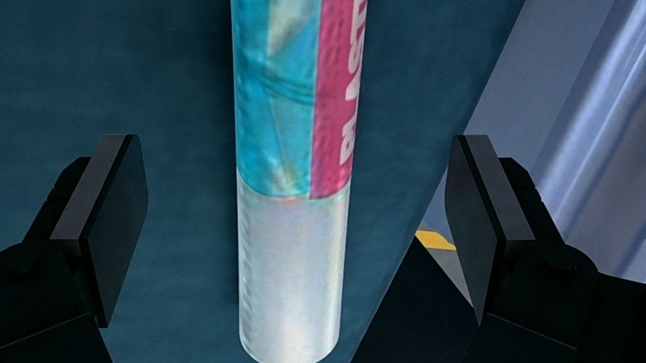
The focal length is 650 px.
Input: Tell me how the hand must move, in its own frame, to be at the plastic wrap roll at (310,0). Report lengths in centimeters. A rough figure will do.
Output: 0 to the right; 2 up; 6 forward
Input: Before grasping pixel (409,199), does the gripper need to go left?
Output: Nope
Input: to reach pixel (178,346) the gripper should move how much each direction in its frame
Report lengths in centimeters. A rough figure will do.
Output: 6 to the left; 16 down; 8 forward
Input: How much do I need to move up or down, in my own frame, to center the gripper on pixel (13,187), in centimeters? A rough figure will do.
Output: 5 down
Input: In the wrist-mounted camera's picture, how far above or below the tool's aim does pixel (409,199) appear, in centimeters? A rough figure will do.
Output: 11 down
Input: How far is pixel (409,199) in front of your fingers, counting only the gripper's forward direction, in centimeters? A rough figure will do. Number only.
Output: 12
Input: Along the gripper's pointing direction, how far is the fingertip plane from pixel (13,187), in centimeters? A rough figure will do. Number only.
Output: 6
